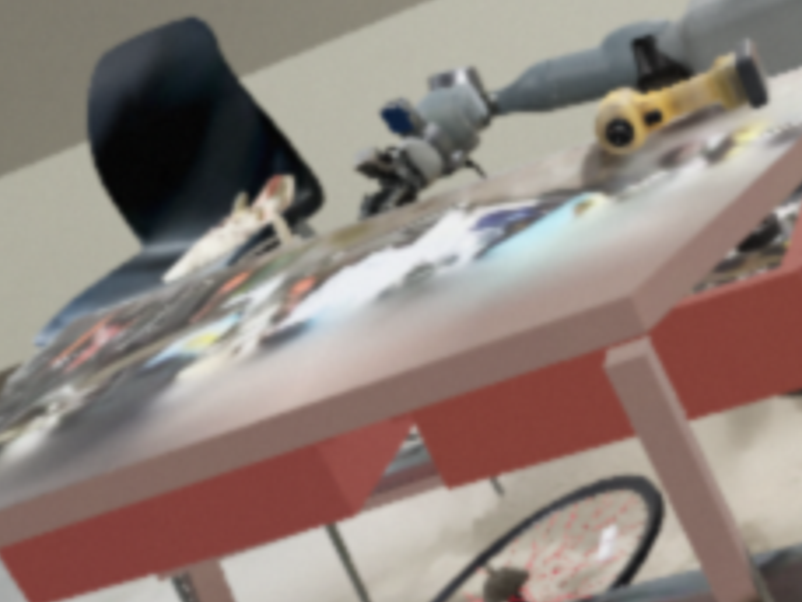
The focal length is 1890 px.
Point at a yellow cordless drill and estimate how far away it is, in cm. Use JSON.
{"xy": [632, 113], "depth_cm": 207.1}
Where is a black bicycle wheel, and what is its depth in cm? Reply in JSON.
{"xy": [499, 589], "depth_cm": 309.0}
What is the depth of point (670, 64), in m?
3.213
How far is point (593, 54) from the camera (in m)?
3.226
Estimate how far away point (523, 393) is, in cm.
192.2
